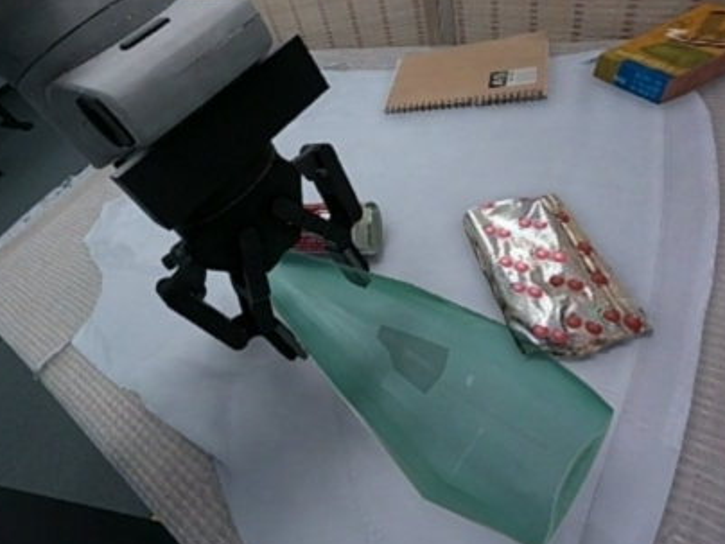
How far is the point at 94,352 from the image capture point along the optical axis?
448 mm

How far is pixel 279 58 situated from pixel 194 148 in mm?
50

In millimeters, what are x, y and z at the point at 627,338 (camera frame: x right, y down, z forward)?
(189, 44, 332)

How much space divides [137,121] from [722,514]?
1.185 feet

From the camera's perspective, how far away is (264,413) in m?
0.362

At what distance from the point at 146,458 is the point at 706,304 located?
18.54 inches

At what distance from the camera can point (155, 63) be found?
11.3cm

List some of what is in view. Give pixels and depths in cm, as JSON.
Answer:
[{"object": "silver foil packet", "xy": [546, 277], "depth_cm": 35.4}, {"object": "translucent green container", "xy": [521, 460], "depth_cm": 17.9}, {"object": "brown spiral notebook", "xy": [440, 85], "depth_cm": 56.1}, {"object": "yellow box", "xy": [652, 63], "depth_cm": 45.1}]

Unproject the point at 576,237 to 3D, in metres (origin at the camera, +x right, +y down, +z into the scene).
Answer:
(0.173, -0.033, 0.361)

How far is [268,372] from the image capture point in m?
0.384

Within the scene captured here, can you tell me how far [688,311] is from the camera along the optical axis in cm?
33.4

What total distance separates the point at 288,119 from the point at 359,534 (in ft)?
0.918

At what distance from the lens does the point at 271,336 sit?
0.257 meters

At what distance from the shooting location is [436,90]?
21.89 inches

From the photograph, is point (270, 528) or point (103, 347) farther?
point (103, 347)

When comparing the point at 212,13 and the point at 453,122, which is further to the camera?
the point at 453,122

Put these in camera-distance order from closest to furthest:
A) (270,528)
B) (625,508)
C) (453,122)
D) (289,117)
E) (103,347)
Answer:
(289,117) → (625,508) → (270,528) → (103,347) → (453,122)

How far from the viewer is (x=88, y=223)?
2.007ft
